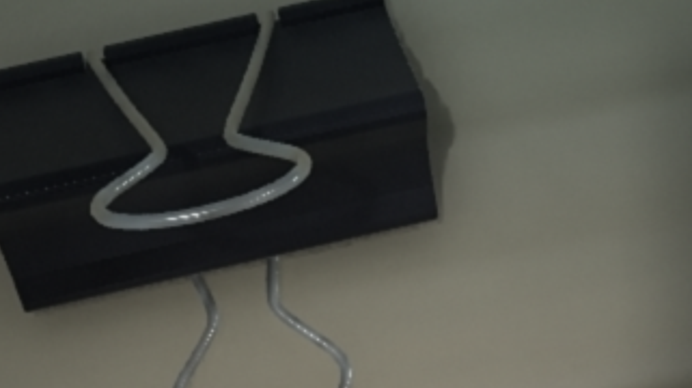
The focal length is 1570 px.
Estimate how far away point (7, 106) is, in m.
0.185
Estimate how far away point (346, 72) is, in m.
0.179
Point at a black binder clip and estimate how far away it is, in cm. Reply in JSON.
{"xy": [78, 136], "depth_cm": 17.6}
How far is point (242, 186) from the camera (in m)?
0.177
